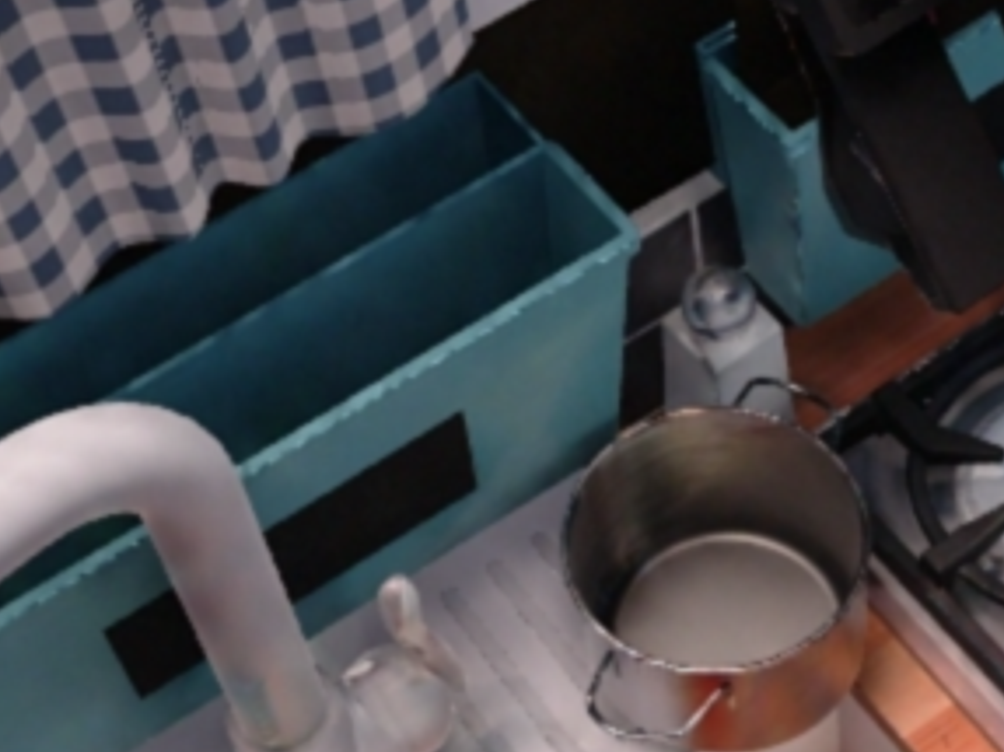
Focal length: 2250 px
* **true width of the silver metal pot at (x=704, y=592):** 9.1 cm.
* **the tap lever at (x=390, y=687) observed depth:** 67.5 cm.
